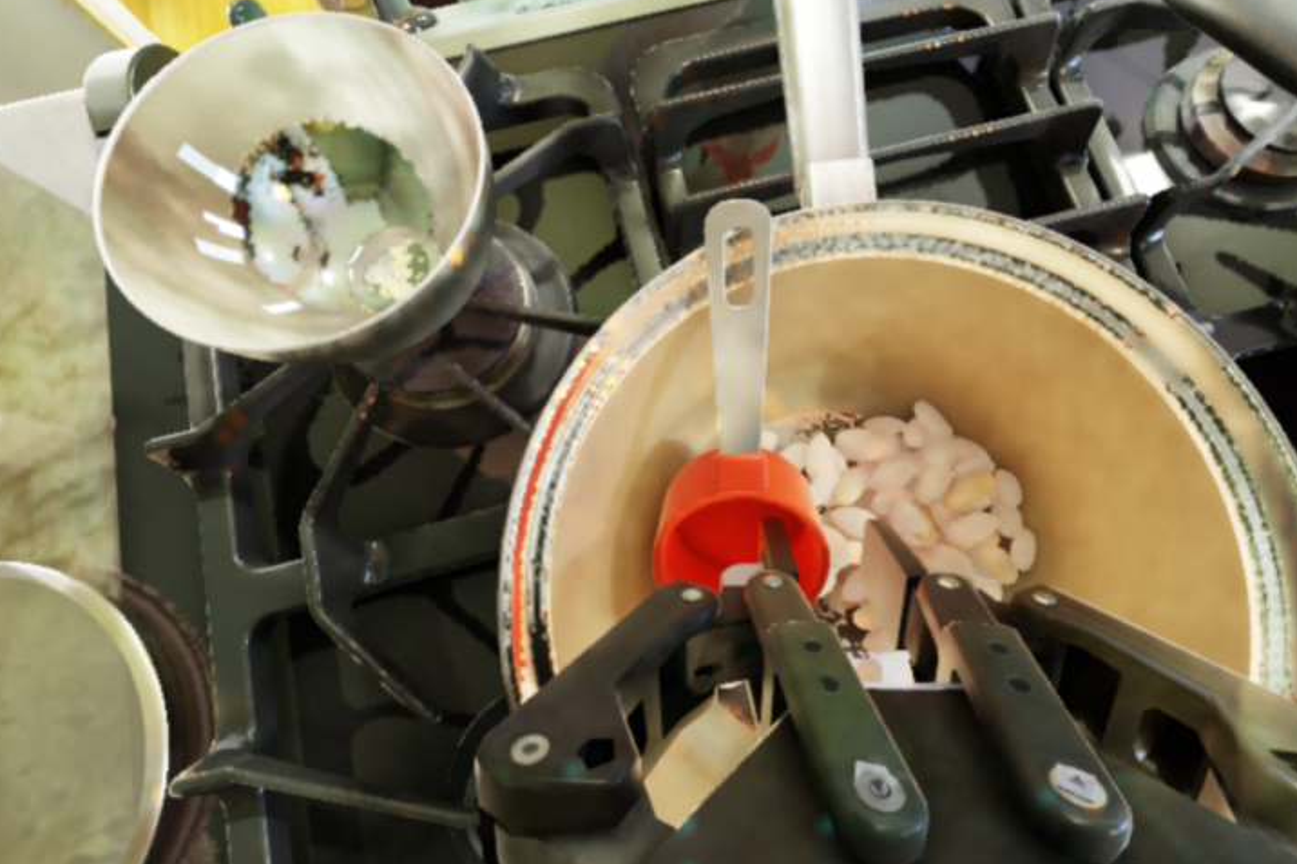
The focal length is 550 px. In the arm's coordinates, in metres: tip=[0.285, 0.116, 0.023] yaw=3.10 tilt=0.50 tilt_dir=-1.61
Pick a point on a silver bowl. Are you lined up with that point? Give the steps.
Silver bowl: pixel (287, 156)
Where the gripper would land: (814, 548)
Offset right in the picture ≈ -0.203 m
Offset up in the picture ≈ 0.150 m
Picture right, in the arm's axes = (cos(yaw), sin(yaw)) = (cos(3.10), sin(3.10)) = (-0.999, 0.042)
Picture up, in the arm's axes = (-sin(yaw), cos(yaw)) = (-0.042, -0.999)
Move = offset right * picture right + offset up * picture up = -0.203 * (-0.999, 0.042) + 0.150 * (-0.042, -0.999) = (0.196, -0.158) m
Goal = tip + move = (0.285, 0.116) + (0.196, -0.158) = (0.481, -0.042) m
Length of the move = sqrt(0.196^2 + (-0.158)^2) = 0.252 m
Lined up (within 0.02 m)? 0.252 >= 0.02, so no
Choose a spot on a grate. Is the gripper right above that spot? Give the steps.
Grate: pixel (216, 453)
Where the gripper would land: (814, 548)
Offset right in the picture ≈ -0.244 m
Offset up in the picture ≈ 0.038 m
Picture right, in the arm's axes = (cos(yaw), sin(yaw)) = (cos(3.10), sin(3.10)) = (-0.999, 0.042)
Picture up, in the arm's axes = (-sin(yaw), cos(yaw)) = (-0.042, -0.999)
Move = offset right * picture right + offset up * picture up = -0.244 * (-0.999, 0.042) + 0.038 * (-0.042, -0.999) = (0.242, -0.048) m
Goal = tip + move = (0.285, 0.116) + (0.242, -0.048) = (0.527, 0.068) m
Length of the move = sqrt(0.242^2 + (-0.048)^2) = 0.247 m
Lined up (within 0.02 m)? 0.247 >= 0.02, so no
